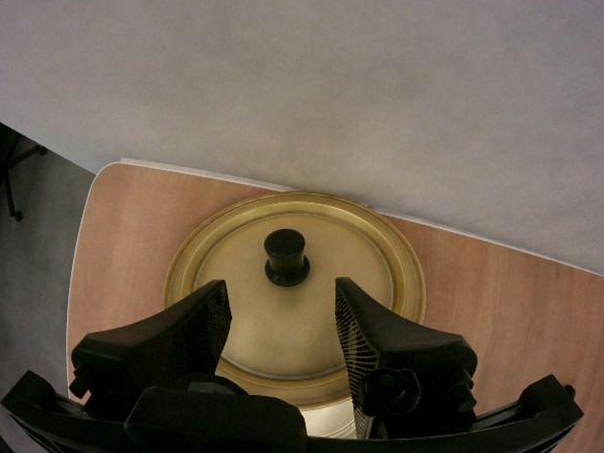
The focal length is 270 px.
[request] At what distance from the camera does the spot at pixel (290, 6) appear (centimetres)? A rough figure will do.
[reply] 6 centimetres
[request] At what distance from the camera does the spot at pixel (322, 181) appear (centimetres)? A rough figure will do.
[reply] 20 centimetres
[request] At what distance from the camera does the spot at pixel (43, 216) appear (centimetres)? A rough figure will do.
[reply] 95 centimetres
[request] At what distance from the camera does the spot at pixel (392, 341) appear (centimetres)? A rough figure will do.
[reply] 5 centimetres
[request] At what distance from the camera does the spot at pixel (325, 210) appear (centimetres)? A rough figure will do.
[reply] 21 centimetres
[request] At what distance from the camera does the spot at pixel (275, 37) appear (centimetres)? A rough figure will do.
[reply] 7 centimetres
